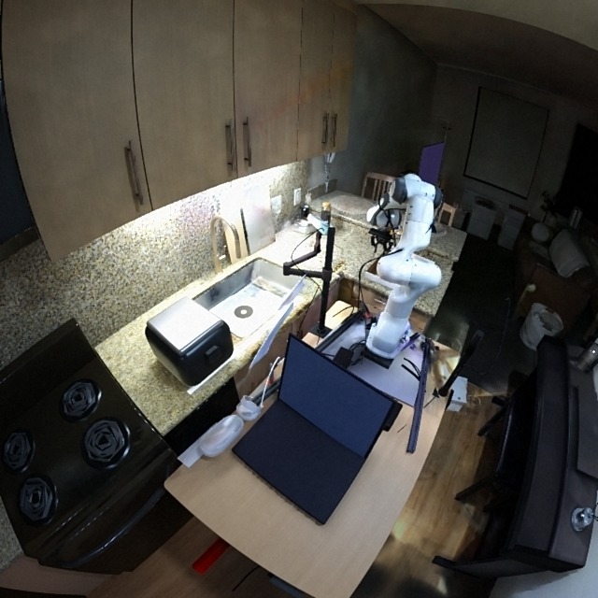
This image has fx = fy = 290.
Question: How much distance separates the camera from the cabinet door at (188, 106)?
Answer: 77.8 centimetres.

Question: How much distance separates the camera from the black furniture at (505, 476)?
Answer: 99.7 centimetres.

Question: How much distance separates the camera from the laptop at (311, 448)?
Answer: 89.5 centimetres.

